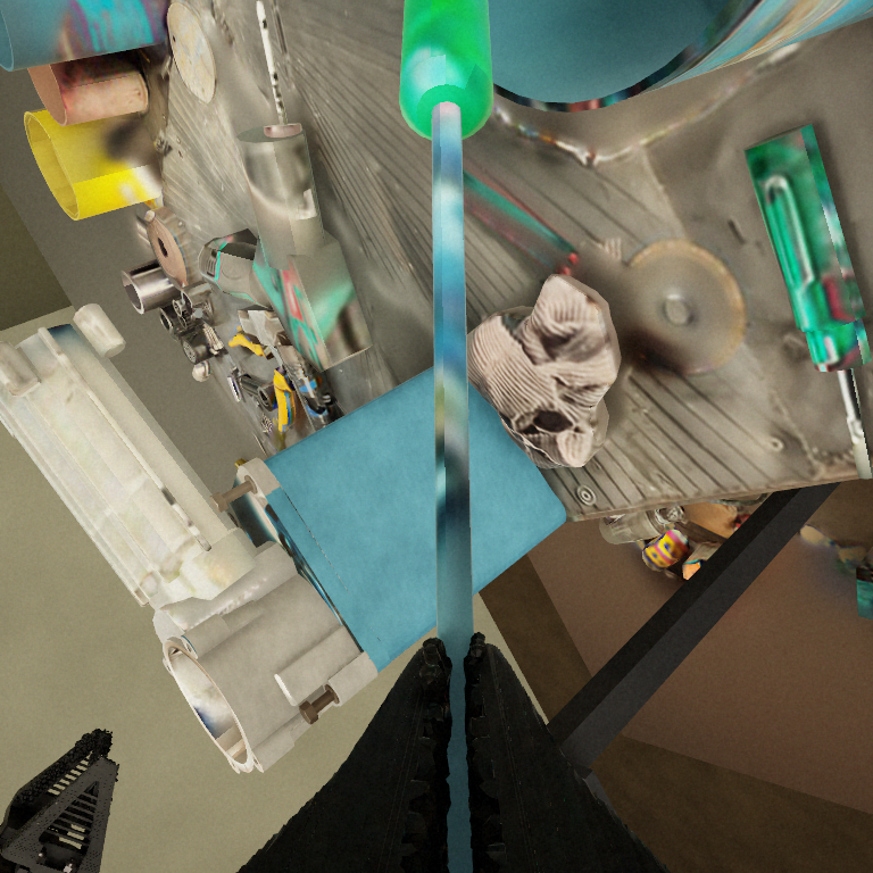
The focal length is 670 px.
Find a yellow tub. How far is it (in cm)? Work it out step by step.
Location: (129, 166)
Opposite edges: (88, 169), (154, 147)
Size in the image = sqrt((154 - 88)^2 + (169 - 147)^2) = 70 px
Physical size: about 6.8 cm
Depth = focal length * physical size / size in the image = 670 * 6.8 / 70 = 65.1 cm
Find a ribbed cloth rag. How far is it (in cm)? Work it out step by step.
Location: (557, 368)
Opposite edges: (513, 308), (605, 434)
Size in the image = sqrt((605 - 513)^2 + (434 - 308)^2) = 156 px
Physical size: about 8.4 cm
Depth = focal length * physical size / size in the image = 670 * 8.4 / 156 = 36.1 cm
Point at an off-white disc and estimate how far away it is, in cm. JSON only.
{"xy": [184, 25], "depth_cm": 52.3}
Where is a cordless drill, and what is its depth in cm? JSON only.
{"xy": [321, 323], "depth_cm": 50.6}
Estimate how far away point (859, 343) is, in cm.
25.0
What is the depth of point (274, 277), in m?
0.519
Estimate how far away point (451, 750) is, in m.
0.084
